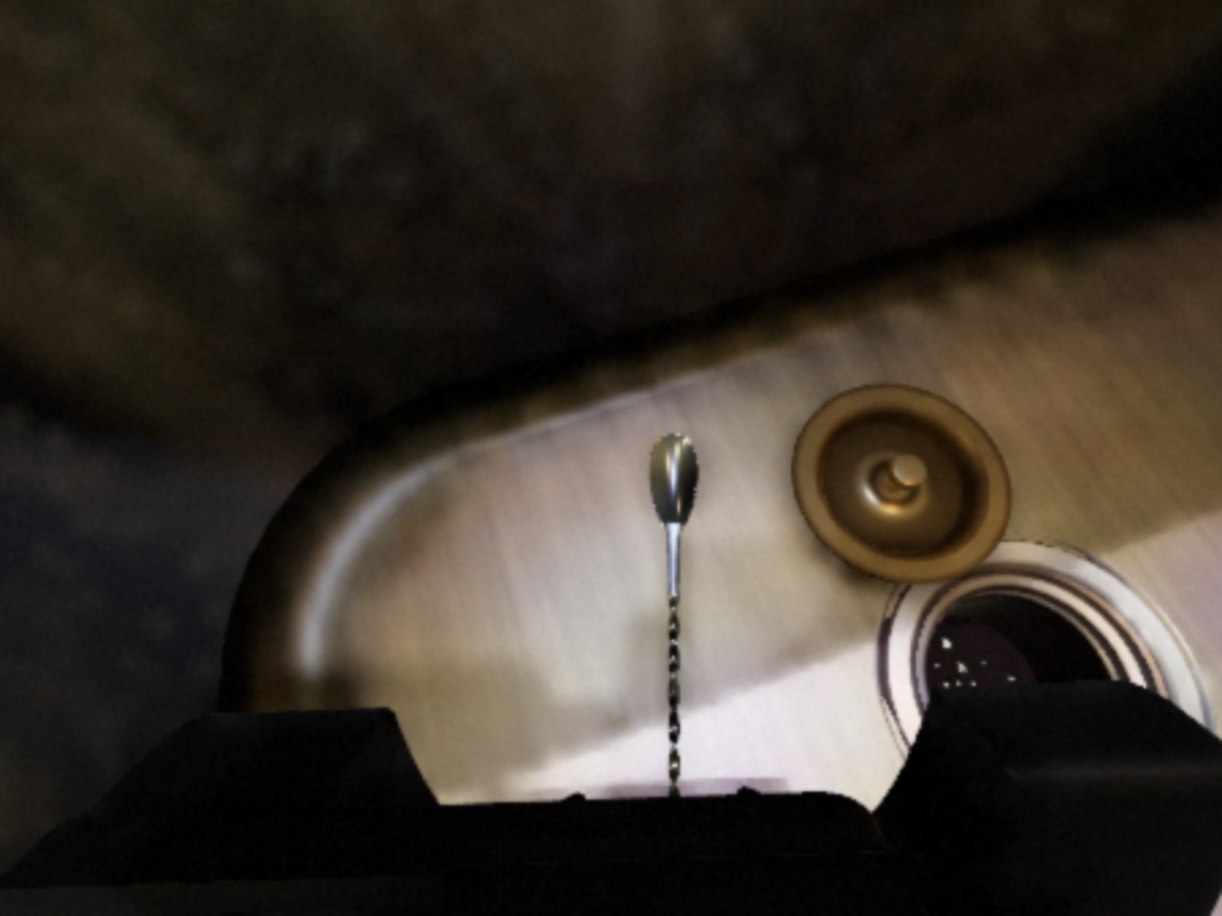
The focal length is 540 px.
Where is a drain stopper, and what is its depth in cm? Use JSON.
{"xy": [892, 472], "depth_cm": 20.0}
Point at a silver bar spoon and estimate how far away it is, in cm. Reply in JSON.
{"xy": [676, 478], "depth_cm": 21.9}
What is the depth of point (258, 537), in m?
0.19
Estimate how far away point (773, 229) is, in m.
0.20
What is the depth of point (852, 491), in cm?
21.3
